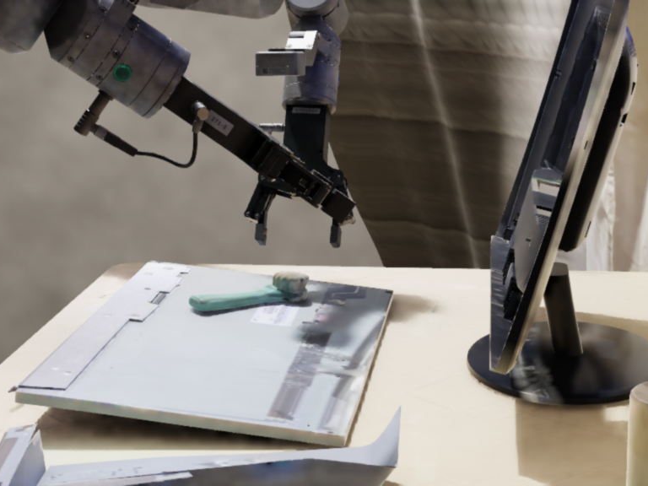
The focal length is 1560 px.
What's the distance to the green handled brush at pixel x=286, y=283 from the camera position?
A. 1.6 metres
B. 3.1 metres

A

What's the distance to the grey panel at pixel x=132, y=349 from the camera position?
A. 1.4 metres
B. 2.0 metres
C. 0.9 metres
D. 2.9 metres

A

What's the distance to the black monitor casing at pixel x=517, y=275 from the camera position?
A. 1.3 metres
B. 2.0 metres

A

What's the distance to the spot at pixel x=528, y=429 from the camera position?
A. 0.7 metres
B. 1.2 metres

B

What's the distance to the spot at pixel x=478, y=218 from the camera position?
A. 0.8 metres
B. 1.2 metres
C. 2.6 metres
D. 1.8 metres

C

